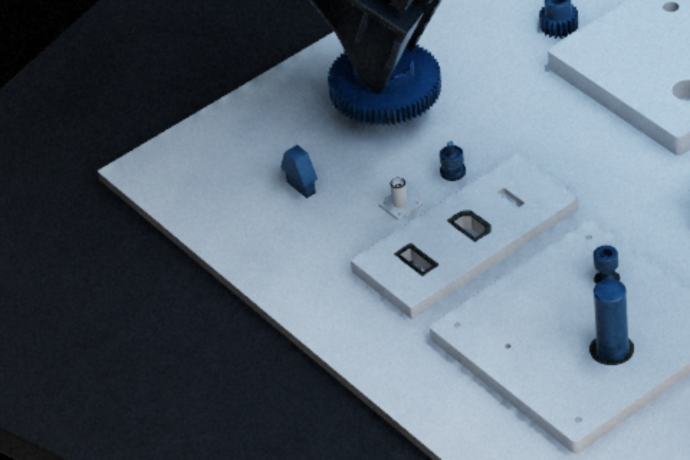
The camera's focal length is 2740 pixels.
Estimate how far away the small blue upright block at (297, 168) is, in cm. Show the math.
Actual size: about 2.8 cm
Endpoints: (290, 149), (308, 196)
Size in the image = sqrt((308 - 290)^2 + (196 - 149)^2) = 50 px
Depth = focal length * actual size / size in the image = 2740 * 2.8 / 50 = 153.4 cm
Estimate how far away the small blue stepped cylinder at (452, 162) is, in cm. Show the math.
Actual size: about 2.1 cm
Endpoints: (452, 143), (452, 180)
Size in the image = 180 - 143 = 37 px
Depth = focal length * actual size / size in the image = 2740 * 2.1 / 37 = 155.5 cm
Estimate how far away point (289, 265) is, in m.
1.433
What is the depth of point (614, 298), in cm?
132.4
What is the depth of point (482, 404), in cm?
134.7
